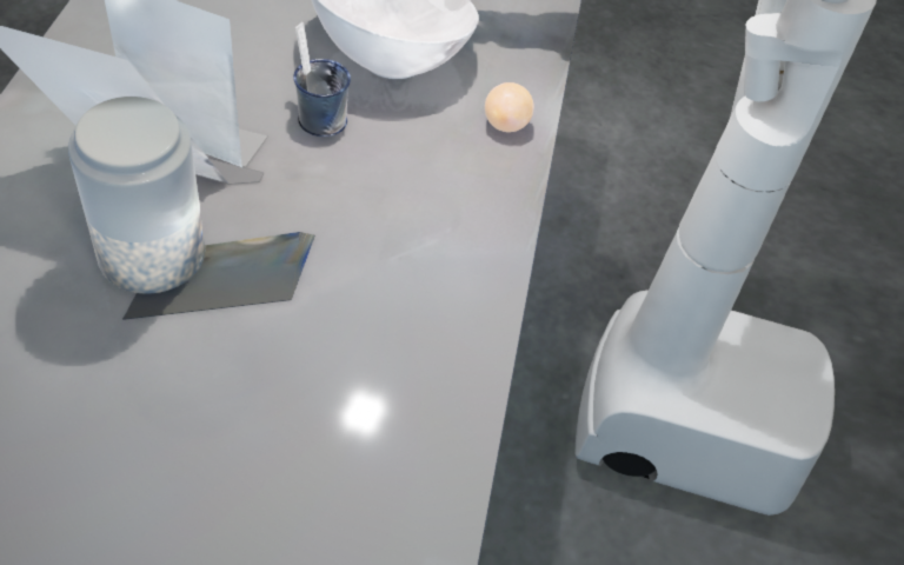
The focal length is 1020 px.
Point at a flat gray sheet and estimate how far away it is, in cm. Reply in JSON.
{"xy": [254, 276], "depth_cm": 155.4}
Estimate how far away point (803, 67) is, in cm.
157.8
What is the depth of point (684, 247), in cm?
192.6
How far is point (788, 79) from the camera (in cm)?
161.4
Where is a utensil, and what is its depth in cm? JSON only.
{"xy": [314, 80], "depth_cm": 174.1}
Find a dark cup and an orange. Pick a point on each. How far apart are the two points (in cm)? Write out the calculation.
Dark cup: at (319, 121), depth: about 172.8 cm
Orange: at (512, 117), depth: about 175.2 cm
Difference across the image: about 32.9 cm
Depth difference = 175.2 - 172.8 = 2.4 cm
Total distance = sqrt(difference across the image^2 + depth difference^2) = sqrt(32.9^2 + 2.4^2) = 33.0 cm
